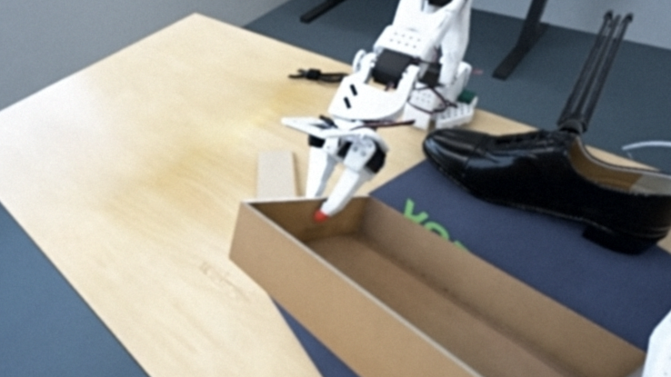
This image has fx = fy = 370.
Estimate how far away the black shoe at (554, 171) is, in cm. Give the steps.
Actual size: about 9.8 cm
Opposite edges: (538, 213), (569, 133)
Apparent size = sqrt((569 - 538)^2 + (213 - 133)^2) = 86 px
Distance from the camera = focal length * actual size / apparent size = 370 * 9.8 / 86 = 42.2 cm
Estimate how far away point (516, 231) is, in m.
0.450
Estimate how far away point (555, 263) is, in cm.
41.8
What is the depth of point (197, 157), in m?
0.591
